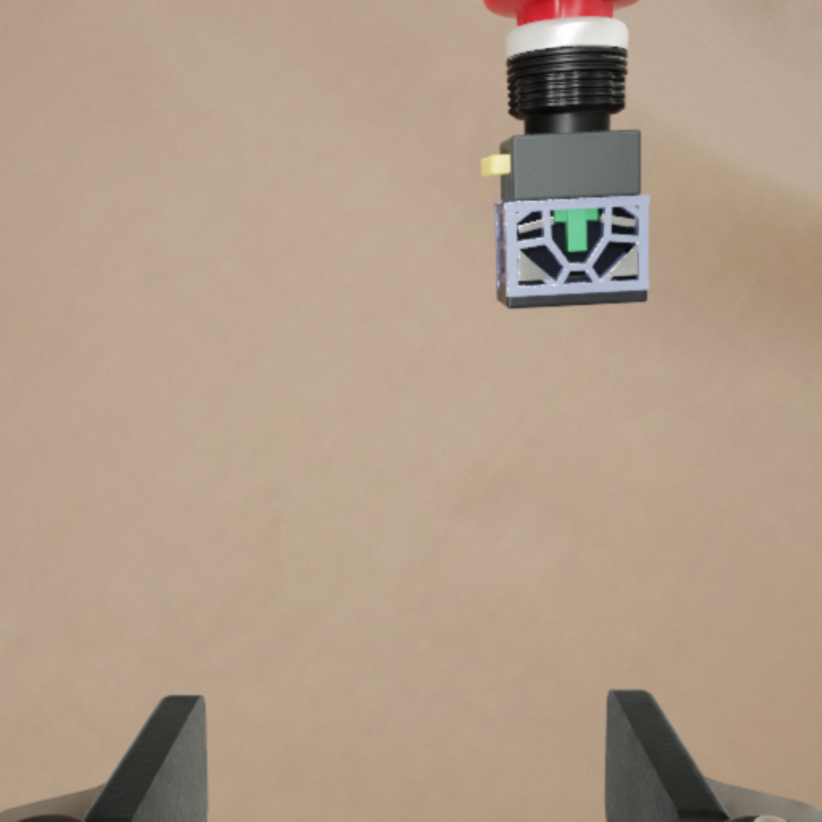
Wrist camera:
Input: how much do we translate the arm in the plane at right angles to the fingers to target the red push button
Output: right 35 mm, up 94 mm
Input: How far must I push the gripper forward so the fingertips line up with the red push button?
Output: about 88 mm
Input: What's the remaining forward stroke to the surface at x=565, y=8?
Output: about 84 mm
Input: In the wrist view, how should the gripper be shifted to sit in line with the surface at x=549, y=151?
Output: right 34 mm, up 105 mm
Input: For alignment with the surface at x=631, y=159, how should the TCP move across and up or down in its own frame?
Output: right 53 mm, up 103 mm
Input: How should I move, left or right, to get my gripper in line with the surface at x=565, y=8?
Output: right
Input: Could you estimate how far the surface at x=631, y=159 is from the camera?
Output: about 220 mm
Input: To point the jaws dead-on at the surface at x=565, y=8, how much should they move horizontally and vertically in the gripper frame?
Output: right 36 mm, up 136 mm
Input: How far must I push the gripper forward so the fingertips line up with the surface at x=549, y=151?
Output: about 87 mm
